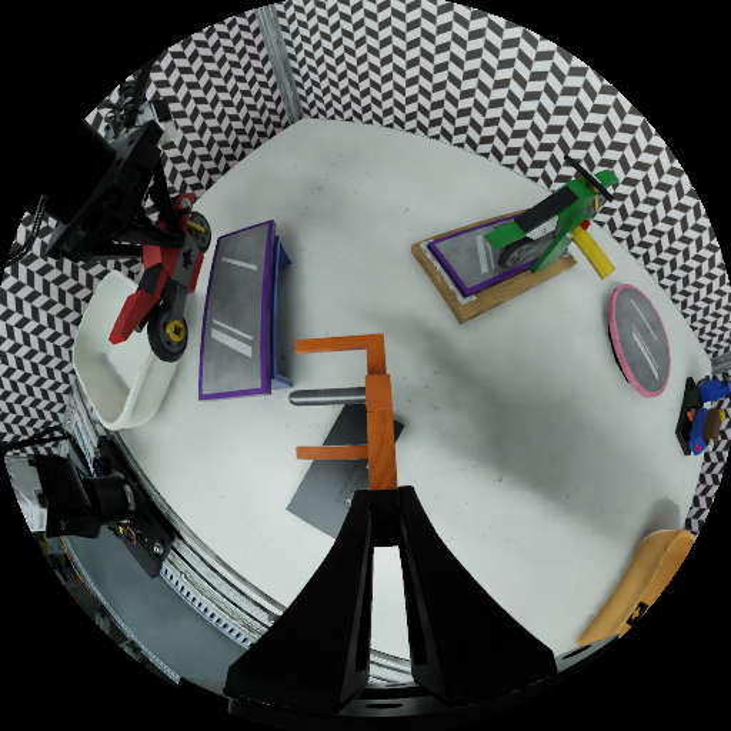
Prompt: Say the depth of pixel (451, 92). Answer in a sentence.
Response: From the viewpoint of this photo, pixel (451, 92) is 23.5 cm away.

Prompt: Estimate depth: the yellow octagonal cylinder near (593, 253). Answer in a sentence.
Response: The range from the camera to the yellow octagonal cylinder near (593, 253) is 15.2 cm.

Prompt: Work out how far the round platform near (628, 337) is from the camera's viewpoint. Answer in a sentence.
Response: Seen from the camera, the round platform near (628, 337) lies at a depth of 19.8 cm.

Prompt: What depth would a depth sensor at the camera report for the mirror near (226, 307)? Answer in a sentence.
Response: From the viewpoint of this photo, the mirror near (226, 307) is 20.6 cm away.

